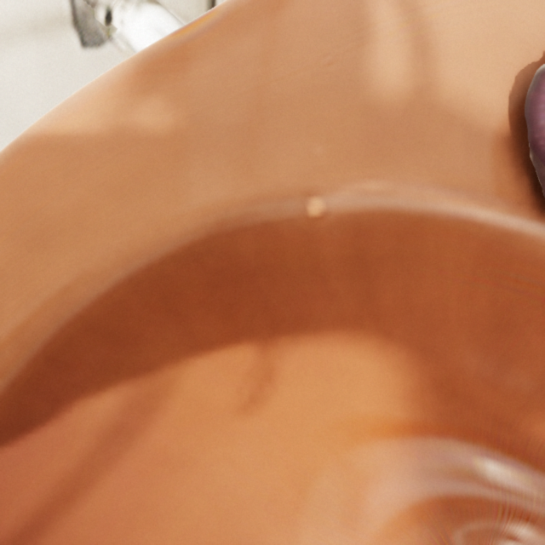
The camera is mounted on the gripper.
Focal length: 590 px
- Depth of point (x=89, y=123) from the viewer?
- 167 mm.
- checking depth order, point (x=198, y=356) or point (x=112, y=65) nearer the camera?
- Point (x=198, y=356).
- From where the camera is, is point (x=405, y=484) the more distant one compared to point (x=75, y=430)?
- Yes.
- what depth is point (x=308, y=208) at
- 171 mm.
